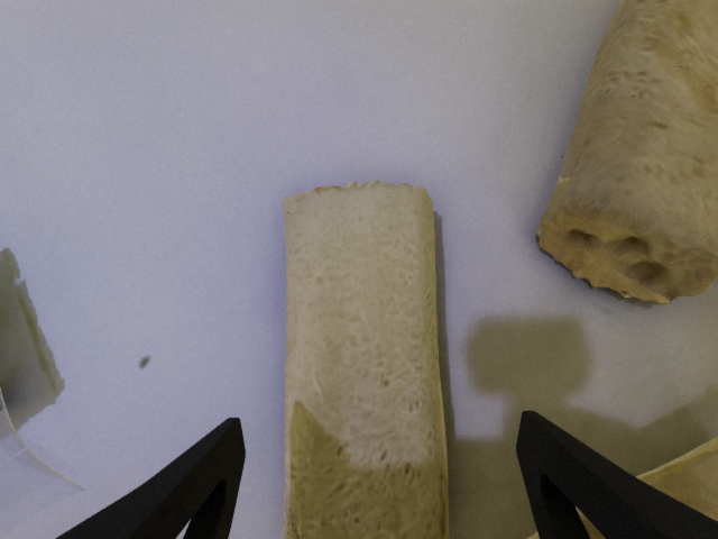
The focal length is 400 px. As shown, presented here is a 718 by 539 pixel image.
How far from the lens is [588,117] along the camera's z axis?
0.520 feet

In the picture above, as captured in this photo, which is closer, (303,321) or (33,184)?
(303,321)

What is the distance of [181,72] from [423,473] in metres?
0.21

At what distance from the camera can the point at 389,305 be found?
0.14 meters

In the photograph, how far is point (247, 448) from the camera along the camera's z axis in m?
0.18

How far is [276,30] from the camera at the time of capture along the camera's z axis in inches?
7.90

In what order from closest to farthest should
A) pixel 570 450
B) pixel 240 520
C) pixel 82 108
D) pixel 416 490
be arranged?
1. pixel 570 450
2. pixel 416 490
3. pixel 240 520
4. pixel 82 108

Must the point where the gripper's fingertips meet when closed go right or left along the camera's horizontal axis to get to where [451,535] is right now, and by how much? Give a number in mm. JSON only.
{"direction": "right", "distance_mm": 35}

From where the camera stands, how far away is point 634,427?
178 mm

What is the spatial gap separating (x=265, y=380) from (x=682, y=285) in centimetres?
17.2

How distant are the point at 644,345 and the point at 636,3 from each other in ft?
0.46

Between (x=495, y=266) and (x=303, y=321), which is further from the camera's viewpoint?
(x=495, y=266)

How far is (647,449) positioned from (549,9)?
8.36 inches

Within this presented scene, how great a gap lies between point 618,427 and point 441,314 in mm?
92

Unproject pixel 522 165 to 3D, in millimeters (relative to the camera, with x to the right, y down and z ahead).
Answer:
(78, -49, 191)

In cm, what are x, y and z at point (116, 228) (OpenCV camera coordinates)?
(-11.6, -2.0, 19.2)

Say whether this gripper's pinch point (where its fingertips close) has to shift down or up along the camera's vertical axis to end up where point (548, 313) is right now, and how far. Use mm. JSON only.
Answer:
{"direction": "up", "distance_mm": 24}

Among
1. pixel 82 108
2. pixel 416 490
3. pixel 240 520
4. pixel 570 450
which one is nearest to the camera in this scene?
pixel 570 450

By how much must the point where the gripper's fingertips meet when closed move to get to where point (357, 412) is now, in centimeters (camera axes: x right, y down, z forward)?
(-0.6, 0.4, 2.7)

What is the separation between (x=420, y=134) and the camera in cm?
19.4

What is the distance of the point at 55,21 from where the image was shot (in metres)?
0.20

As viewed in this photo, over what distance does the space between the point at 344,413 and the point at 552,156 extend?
0.15 m

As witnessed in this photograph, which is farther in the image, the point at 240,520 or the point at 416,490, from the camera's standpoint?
the point at 240,520

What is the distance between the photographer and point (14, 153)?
19.7cm

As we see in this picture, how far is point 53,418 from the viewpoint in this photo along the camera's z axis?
0.18 m

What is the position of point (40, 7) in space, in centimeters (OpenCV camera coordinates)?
(-16.2, -13.3, 20.4)

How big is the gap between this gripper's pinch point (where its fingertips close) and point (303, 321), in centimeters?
5.0
